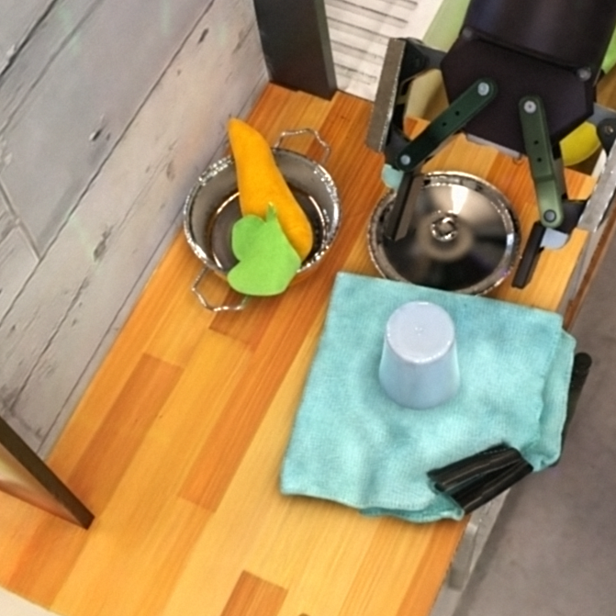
Question: distance camera pixel (x=212, y=522)
Answer in inches. Round it.
Answer: 25 inches

Question: Guess how far the blue cloth near (x=358, y=419) is from the lens. Answer in inches. Round it.
Answer: 26 inches

Question: Tell me how far into the scene the light blue cup near (x=420, y=330) sits, measured from the camera. Answer in inches. Round it.
Answer: 24 inches

